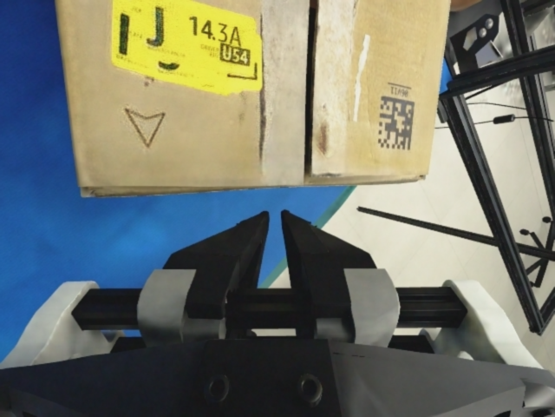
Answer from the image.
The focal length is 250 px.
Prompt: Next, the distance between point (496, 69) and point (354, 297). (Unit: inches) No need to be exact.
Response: 13 inches

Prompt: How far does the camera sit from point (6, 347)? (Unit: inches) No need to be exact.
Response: 7 inches

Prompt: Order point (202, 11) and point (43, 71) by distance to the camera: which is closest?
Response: Point (202, 11)

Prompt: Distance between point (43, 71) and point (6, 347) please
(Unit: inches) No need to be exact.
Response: 8 inches

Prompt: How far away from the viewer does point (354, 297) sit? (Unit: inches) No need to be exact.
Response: 3 inches

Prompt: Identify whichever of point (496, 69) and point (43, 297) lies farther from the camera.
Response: Point (496, 69)

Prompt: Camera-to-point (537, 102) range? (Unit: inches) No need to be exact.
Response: 16 inches

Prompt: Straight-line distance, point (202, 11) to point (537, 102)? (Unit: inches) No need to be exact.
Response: 22 inches

